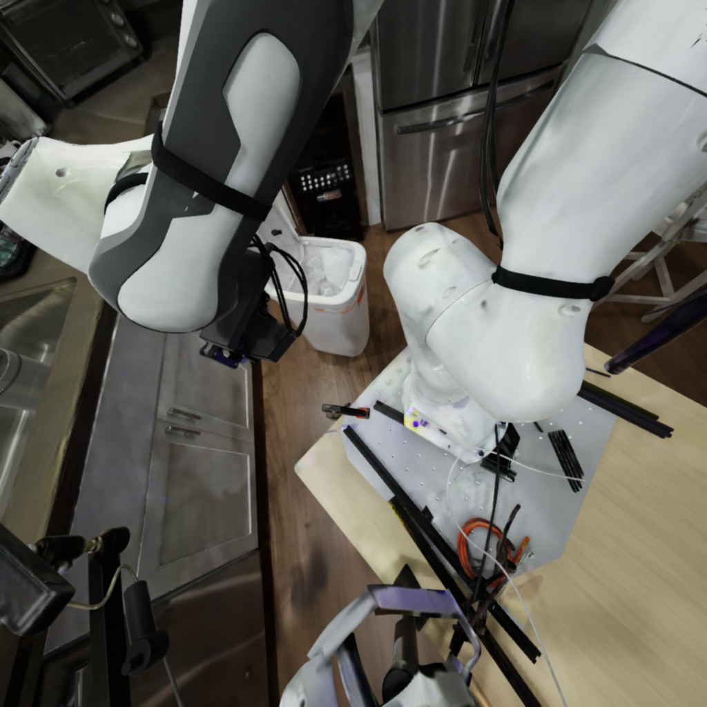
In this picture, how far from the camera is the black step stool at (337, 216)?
Around 171 centimetres.
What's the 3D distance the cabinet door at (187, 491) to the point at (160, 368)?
Around 38 centimetres.
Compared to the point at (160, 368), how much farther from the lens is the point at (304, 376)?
Around 72 centimetres.
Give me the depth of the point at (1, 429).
Around 79 centimetres.
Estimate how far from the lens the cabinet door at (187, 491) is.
Around 83 centimetres.
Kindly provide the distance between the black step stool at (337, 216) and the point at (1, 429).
Around 168 centimetres.
